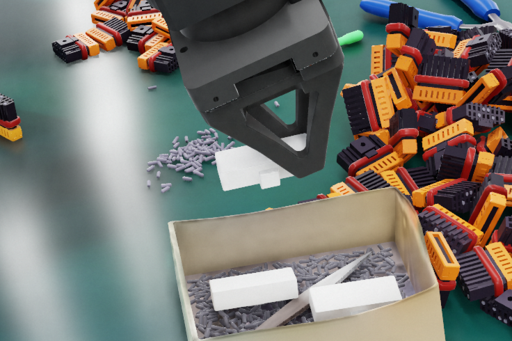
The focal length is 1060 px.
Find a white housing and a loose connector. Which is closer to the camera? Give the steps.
White housing: pixel (269, 291), depth ≈ 59.3 cm
Loose connector: pixel (83, 43), depth ≈ 91.1 cm
Compare the depths: 59.3 < 91.1
Closer to the camera: white housing
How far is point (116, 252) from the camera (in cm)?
67.2
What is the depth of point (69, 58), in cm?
90.1
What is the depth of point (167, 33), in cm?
89.7
